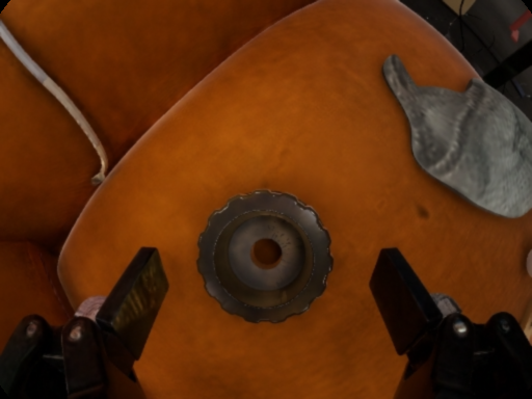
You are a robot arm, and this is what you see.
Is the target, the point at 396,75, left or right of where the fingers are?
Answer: Right.
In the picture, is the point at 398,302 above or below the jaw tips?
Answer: Below.
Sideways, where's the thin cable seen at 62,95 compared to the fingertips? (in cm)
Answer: Left by 10.5 centimetres.
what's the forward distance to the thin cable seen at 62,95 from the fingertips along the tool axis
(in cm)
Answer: 1.2 centimetres.
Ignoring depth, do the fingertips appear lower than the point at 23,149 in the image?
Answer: Yes.
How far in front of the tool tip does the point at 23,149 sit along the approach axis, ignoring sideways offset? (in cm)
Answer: 0.9 centimetres.
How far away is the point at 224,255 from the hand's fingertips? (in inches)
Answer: 0.9 inches.
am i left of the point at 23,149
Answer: No.
